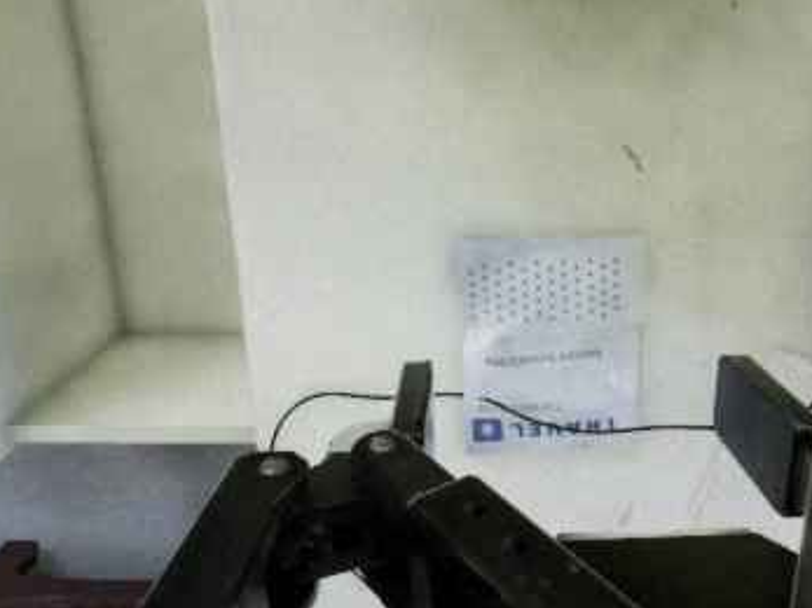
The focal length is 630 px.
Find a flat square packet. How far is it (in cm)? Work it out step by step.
Position in the image: (579, 340)
Endpoints: (463, 348), (643, 340)
Span in the image = √((643 − 463)² + (348 − 340)²) = 180 px
Actual span ≈ 6.0 cm
Distance = focal length × actual span / span in the image = 630 × 6.0 / 180 = 21.0 cm
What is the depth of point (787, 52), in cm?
18.4
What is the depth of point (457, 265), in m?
0.197
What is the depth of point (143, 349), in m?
0.385
